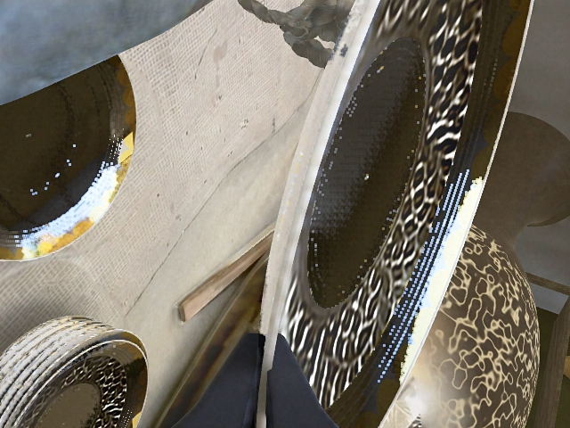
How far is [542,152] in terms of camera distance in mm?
1425

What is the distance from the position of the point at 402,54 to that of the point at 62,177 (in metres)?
0.412

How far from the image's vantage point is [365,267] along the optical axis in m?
0.214

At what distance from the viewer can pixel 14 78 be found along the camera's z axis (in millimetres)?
145

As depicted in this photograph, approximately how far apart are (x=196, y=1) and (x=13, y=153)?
0.338 meters

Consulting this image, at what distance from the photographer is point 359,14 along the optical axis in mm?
88

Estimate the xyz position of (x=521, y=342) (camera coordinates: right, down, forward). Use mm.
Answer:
(417, 227, 974)

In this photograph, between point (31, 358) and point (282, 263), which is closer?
point (282, 263)

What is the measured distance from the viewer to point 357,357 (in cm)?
21.9

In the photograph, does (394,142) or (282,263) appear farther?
(394,142)

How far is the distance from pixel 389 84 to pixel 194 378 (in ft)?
2.780

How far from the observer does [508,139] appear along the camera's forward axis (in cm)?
145.5

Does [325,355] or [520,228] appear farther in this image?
[520,228]

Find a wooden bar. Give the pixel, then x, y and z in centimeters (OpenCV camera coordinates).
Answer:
(222, 275), at (-11.0, 10.7, 96.6)

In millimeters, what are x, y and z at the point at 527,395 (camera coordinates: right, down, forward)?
(430, 321, 979)

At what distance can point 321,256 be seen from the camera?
0.551 feet

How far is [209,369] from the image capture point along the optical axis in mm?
921
